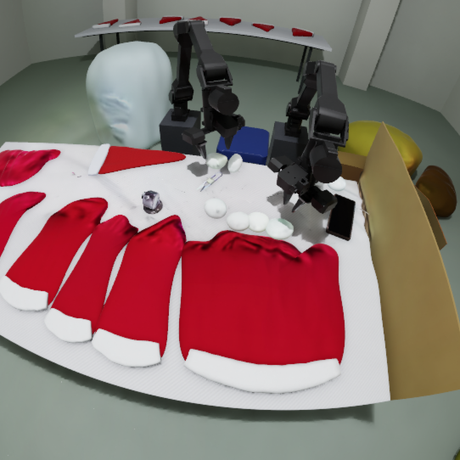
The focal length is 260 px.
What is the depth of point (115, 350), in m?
0.419
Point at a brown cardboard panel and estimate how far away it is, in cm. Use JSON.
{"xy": [395, 231], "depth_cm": 61.6}
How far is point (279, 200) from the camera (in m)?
0.772
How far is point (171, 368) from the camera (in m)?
0.440
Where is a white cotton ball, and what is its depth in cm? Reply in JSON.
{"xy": [213, 208], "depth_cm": 66.0}
